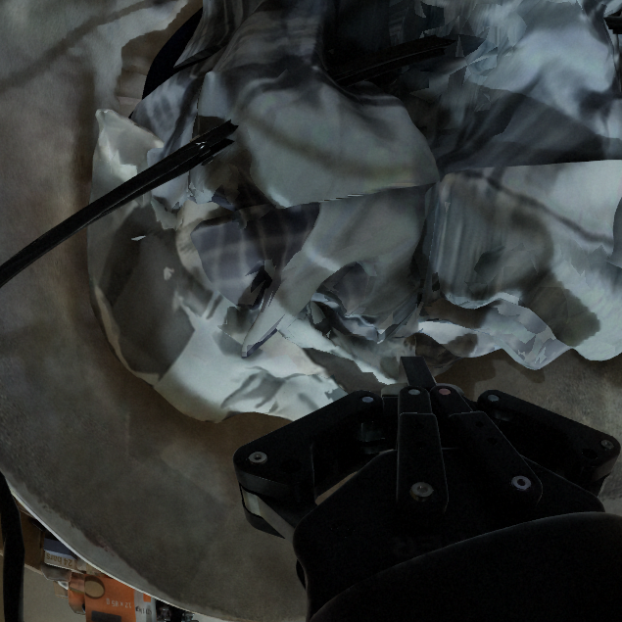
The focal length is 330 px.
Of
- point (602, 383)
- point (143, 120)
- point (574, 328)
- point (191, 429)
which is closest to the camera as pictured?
point (574, 328)

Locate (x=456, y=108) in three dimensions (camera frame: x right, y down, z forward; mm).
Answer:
(55, -81, 105)

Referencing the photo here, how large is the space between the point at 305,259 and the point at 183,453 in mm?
128

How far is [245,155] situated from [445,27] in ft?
0.266

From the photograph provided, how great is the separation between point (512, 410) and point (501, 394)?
0.012 m

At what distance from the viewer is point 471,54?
75 mm

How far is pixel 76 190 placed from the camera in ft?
0.513

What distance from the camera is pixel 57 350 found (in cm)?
12.4

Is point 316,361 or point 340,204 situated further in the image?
point 316,361

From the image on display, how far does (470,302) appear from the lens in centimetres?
10.8

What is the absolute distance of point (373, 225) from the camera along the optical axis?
0.366 feet

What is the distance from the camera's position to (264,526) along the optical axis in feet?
0.273

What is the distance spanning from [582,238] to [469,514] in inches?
3.16

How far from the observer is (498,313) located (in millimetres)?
127

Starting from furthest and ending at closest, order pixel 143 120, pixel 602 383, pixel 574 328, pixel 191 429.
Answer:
pixel 191 429 > pixel 143 120 > pixel 602 383 > pixel 574 328

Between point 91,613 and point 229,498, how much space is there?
55.23 inches

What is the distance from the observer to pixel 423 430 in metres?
0.086

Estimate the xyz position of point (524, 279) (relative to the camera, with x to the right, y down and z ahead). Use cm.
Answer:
(6.5, -1.1, 8.7)

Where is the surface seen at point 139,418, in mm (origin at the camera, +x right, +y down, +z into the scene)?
(-94, 57, 158)

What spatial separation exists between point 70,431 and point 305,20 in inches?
7.52

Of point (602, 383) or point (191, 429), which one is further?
point (191, 429)

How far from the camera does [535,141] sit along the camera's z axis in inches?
3.25

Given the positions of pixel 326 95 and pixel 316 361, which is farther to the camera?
pixel 316 361
